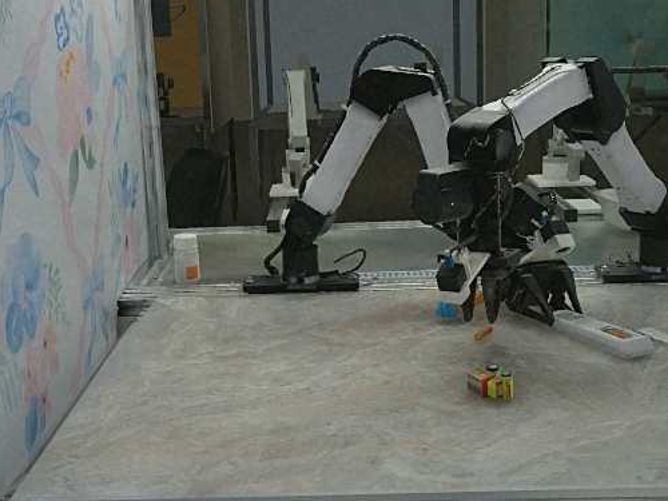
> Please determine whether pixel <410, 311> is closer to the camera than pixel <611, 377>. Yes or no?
No.
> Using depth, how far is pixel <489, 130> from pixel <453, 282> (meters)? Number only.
0.21
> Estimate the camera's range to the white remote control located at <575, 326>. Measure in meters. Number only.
1.34
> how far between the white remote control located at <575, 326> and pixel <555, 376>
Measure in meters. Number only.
0.16
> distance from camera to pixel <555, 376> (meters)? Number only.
1.21
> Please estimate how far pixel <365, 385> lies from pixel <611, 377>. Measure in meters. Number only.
0.31
